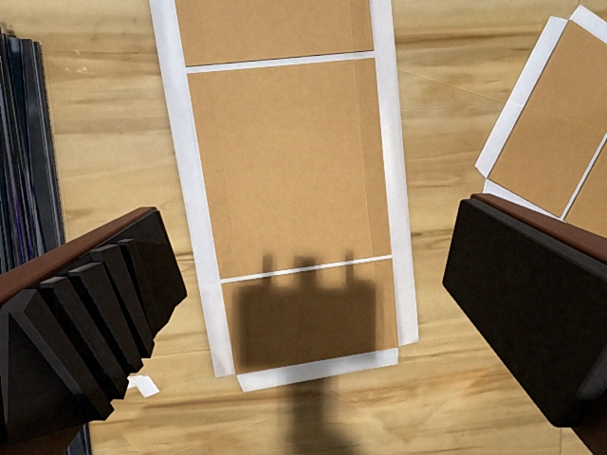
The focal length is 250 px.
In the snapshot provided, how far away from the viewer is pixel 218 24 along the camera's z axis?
24.3 centimetres

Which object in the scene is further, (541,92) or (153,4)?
(541,92)

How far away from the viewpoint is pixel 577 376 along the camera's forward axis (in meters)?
0.034

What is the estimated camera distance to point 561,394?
1.42 inches

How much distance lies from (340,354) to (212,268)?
175 mm

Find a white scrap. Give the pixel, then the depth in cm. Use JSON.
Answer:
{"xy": [144, 387], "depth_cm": 27.5}

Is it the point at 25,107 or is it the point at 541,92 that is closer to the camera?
the point at 25,107

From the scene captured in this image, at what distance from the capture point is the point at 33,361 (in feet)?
0.110

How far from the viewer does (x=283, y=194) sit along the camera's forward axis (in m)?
0.264

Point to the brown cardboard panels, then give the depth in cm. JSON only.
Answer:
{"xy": [331, 133], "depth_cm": 26.2}

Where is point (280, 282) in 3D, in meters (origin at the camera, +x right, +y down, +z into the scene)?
(-0.026, 0.061, 0.273)

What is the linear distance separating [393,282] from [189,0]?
14.02 inches

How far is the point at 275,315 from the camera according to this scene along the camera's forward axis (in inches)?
10.87

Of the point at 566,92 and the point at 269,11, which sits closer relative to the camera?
the point at 269,11

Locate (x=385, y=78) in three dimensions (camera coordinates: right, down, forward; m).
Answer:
(0.087, -0.159, 0.263)

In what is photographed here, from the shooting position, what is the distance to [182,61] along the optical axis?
0.245 m

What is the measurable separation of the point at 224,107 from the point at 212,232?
128mm

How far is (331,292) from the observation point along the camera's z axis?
27.9 centimetres

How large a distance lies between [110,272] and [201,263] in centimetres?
23.3
